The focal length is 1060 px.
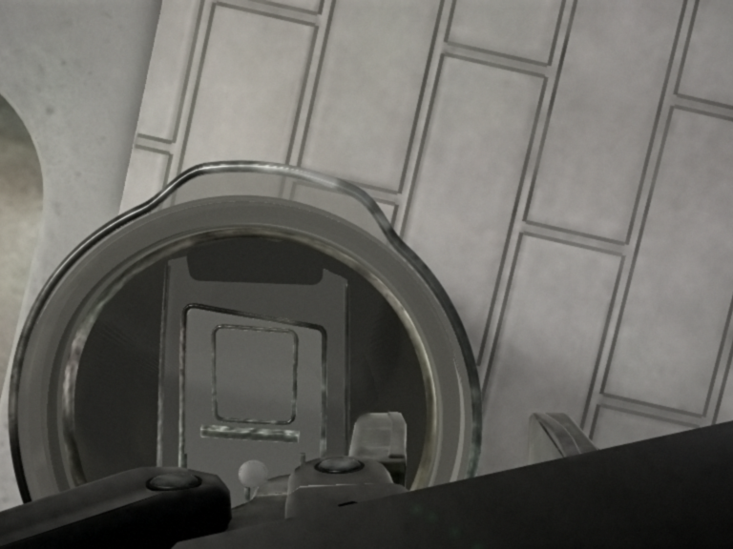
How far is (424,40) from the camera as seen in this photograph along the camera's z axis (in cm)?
33.6

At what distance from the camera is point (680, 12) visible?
0.333 metres

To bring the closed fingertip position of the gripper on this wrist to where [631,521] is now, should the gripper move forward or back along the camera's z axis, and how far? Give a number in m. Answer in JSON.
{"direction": "back", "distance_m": 0.139}

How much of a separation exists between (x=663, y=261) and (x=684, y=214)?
1.6 cm

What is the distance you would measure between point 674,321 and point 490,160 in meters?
0.079

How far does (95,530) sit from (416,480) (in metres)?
0.113

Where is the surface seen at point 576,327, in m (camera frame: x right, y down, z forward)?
(0.068, 0.017, 0.341)

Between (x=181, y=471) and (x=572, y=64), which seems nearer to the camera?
(x=181, y=471)

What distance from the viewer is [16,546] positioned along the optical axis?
9.4 cm

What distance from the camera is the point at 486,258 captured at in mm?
340

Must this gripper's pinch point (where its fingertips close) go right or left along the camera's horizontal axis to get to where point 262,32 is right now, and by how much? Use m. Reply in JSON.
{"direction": "left", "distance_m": 0.048}

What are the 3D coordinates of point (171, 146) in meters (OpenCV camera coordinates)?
(-0.062, -0.041, 0.340)

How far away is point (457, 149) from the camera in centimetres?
33.8

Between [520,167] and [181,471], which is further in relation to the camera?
[520,167]

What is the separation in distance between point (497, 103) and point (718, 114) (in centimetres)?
7.0

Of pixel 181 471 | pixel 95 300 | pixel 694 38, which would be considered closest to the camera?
pixel 181 471

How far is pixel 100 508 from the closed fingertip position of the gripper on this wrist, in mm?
73

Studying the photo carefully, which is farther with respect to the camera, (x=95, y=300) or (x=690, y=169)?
(x=690, y=169)

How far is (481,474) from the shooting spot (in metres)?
0.345

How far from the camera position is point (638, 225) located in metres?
0.338

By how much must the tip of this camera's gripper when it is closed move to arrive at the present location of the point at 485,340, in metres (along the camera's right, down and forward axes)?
(0.023, -0.010, 0.176)

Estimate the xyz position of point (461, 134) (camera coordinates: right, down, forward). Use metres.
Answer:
(0.030, -0.045, 0.338)

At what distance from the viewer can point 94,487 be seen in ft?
0.369

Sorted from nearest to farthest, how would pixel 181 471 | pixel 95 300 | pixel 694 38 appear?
pixel 181 471 → pixel 95 300 → pixel 694 38

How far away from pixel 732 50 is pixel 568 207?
72 mm

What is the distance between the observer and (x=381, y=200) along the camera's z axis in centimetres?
34.0

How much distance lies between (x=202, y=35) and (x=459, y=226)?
0.334ft
